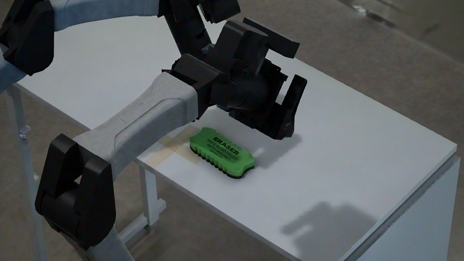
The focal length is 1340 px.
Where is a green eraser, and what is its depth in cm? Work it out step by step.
Pixel: (220, 156)
Endpoints: (213, 165), (229, 140)
Size in the image = sqrt((229 - 213)**2 + (165 - 140)**2) = 30 px
True size ~ 5.6 cm
Depth = focal length * true size / size in the image = 1340 * 5.6 / 30 = 250.1 cm
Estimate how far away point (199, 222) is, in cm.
329.0
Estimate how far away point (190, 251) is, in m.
3.223
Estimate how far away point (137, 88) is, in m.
2.547
